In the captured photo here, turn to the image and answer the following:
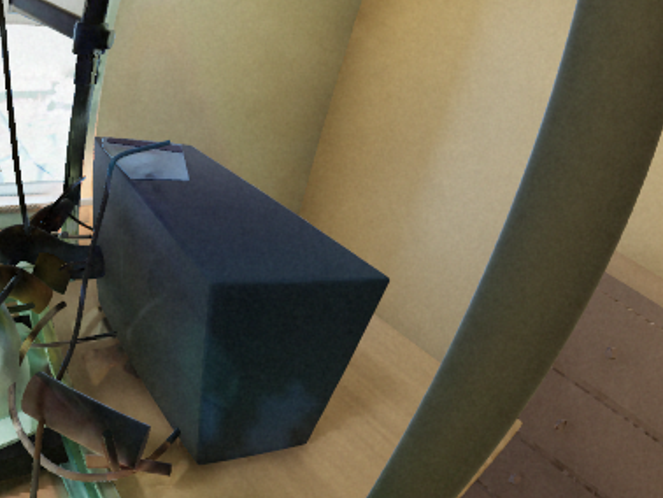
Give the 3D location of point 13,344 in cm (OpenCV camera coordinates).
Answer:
(-23.9, 7.0, 23.6)

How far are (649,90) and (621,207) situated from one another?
2.9cm

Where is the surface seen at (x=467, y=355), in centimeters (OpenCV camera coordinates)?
(3.8, 3.0, 10.9)

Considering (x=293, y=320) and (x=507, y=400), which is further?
(x=293, y=320)

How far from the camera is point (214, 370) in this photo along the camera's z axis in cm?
23.6

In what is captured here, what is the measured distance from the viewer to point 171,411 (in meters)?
0.327

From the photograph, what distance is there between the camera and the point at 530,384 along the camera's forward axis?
0.102 m

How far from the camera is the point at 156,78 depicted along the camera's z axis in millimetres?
1278

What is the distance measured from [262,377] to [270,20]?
156.6 centimetres

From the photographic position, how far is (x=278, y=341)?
24.3 centimetres

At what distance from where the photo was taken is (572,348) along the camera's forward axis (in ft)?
2.566

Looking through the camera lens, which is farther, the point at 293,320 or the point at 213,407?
the point at 213,407

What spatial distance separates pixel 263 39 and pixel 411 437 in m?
1.653

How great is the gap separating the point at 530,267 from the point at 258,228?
19.9cm

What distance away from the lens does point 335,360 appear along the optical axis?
288 mm

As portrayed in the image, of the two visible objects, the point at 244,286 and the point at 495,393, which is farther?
the point at 244,286

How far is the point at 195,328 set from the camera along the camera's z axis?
22.5 centimetres
